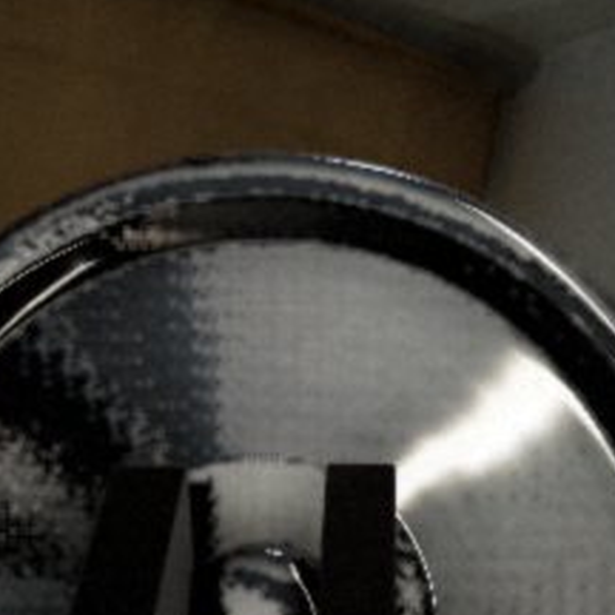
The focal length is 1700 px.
what is distance of point 568,78 to the camera
Answer: The range from the camera to point 568,78 is 36.7 cm.
please estimate depth for point 411,15
Answer: The depth at point 411,15 is 36.3 cm.
In the actual world, point 411,15 is how far from point 568,78?
Answer: From point 411,15 to point 568,78 it is 3.7 cm.
Camera-wise, point 496,58 or point 197,343, which is closer?
Answer: Of the two, point 496,58 and point 197,343, the one nearest the camera is point 197,343.
How far are point 197,343 and point 52,297 from each other?
Answer: Point 52,297 lies at a distance from point 197,343 of about 1.6 cm.
Point 52,297 is how far from the camera?
Answer: Point 52,297 has a depth from the camera of 17.8 cm.
